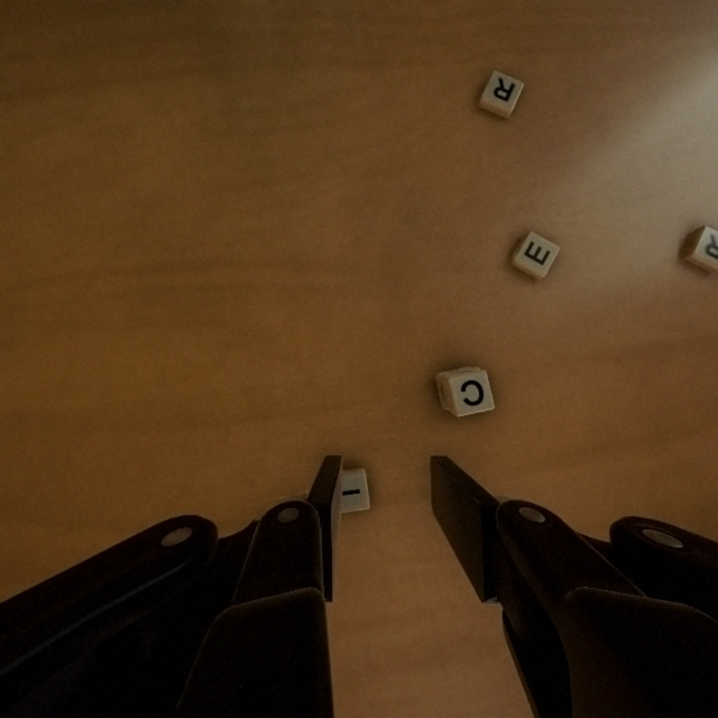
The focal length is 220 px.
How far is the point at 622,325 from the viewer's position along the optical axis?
0.387ft

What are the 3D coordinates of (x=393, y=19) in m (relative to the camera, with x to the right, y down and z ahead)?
(0.019, -0.193, 0.126)

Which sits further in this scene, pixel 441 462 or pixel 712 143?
pixel 712 143

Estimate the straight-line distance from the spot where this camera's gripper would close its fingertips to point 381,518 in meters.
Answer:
0.039

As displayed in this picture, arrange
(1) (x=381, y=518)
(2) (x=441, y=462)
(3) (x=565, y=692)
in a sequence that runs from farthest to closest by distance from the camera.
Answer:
1. (1) (x=381, y=518)
2. (2) (x=441, y=462)
3. (3) (x=565, y=692)

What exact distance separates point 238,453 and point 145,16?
0.248 m

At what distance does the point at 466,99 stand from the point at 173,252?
0.595 ft

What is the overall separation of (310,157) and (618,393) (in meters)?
0.206

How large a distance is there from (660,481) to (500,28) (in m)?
0.261

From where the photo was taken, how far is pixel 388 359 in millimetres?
116

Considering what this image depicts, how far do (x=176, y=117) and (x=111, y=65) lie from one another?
4.8 centimetres

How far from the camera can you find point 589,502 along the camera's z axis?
11.3 centimetres

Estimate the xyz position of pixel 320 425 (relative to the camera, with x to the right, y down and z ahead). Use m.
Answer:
(-0.020, 0.034, 0.114)

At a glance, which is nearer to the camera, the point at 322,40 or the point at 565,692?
the point at 565,692

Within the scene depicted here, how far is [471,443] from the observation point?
0.114 metres

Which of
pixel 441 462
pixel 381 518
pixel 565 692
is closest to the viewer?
pixel 565 692

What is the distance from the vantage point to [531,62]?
12.6 cm

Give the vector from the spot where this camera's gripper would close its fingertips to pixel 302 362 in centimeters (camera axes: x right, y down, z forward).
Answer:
(-4.0, -4.6, 2.6)

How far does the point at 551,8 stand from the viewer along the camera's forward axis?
0.128 m

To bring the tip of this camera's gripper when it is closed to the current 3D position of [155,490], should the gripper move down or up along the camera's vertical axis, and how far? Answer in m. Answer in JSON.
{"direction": "down", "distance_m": 0.018}

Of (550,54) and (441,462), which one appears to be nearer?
(441,462)

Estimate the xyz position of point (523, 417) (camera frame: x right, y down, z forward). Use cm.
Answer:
(8.5, 3.0, 11.5)

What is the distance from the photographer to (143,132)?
4.78 inches

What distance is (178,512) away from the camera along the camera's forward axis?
0.111 meters

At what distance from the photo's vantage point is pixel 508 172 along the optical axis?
0.122 m

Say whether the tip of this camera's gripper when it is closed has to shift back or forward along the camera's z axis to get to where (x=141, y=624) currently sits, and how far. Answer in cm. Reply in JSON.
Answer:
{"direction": "back", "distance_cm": 5.7}

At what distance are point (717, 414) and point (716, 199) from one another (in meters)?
0.117
